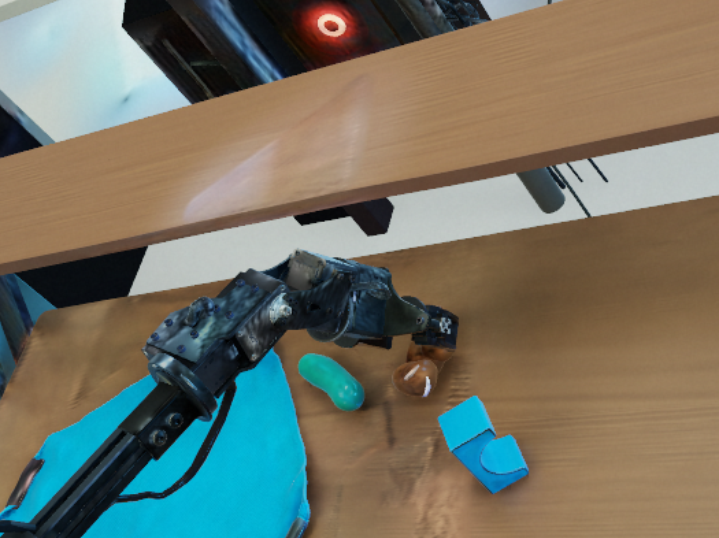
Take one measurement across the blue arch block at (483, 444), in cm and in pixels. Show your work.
True size ≈ 3.0 cm
Edges: (461, 464), (495, 434)
Size in the image = √((495 − 461)² + (464 − 434)²) = 45 px
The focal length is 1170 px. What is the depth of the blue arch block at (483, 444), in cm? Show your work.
Distance from the camera = focal length × true size / size in the image = 1170 × 3.0 / 45 = 78.0 cm
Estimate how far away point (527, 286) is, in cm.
86.6
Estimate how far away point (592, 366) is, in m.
0.79
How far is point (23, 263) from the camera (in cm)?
101.8
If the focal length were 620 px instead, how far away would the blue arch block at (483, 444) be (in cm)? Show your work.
Distance from the camera = focal length × true size / size in the image = 620 × 3.0 / 45 = 41.3 cm
